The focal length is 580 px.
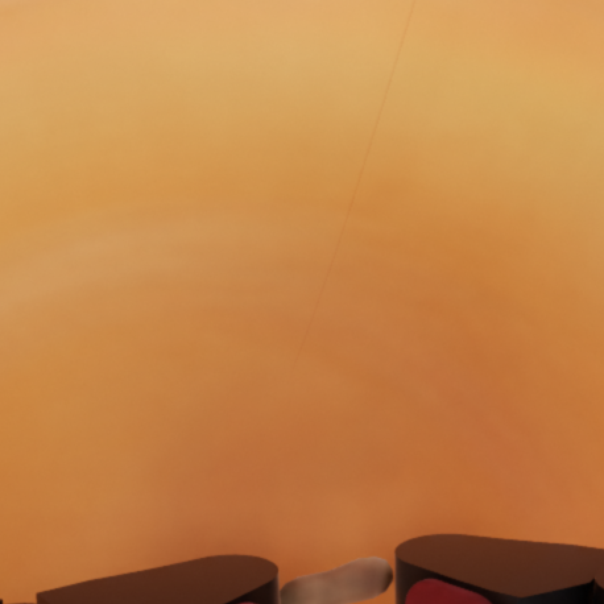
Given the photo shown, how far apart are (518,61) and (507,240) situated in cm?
6.4

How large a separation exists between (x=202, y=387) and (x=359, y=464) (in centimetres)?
6.6

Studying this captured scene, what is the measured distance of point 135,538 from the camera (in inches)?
7.21

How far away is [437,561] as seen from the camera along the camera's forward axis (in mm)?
126

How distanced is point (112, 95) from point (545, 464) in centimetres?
21.0

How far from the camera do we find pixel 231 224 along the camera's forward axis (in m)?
0.233

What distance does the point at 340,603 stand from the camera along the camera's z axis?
0.132 metres

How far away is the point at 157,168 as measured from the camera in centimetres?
21.7

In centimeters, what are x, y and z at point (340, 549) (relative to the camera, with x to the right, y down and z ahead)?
(1.4, 8.4, 18.5)

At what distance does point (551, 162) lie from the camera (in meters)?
0.178

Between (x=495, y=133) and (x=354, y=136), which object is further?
(x=354, y=136)

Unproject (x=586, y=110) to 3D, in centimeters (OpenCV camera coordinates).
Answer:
(9.2, -6.2, 16.4)

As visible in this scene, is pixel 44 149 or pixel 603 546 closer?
pixel 603 546

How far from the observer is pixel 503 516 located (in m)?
0.192

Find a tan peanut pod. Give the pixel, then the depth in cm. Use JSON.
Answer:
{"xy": [379, 578], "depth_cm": 13.4}

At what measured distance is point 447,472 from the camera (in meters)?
0.202

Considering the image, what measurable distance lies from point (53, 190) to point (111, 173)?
2.5cm
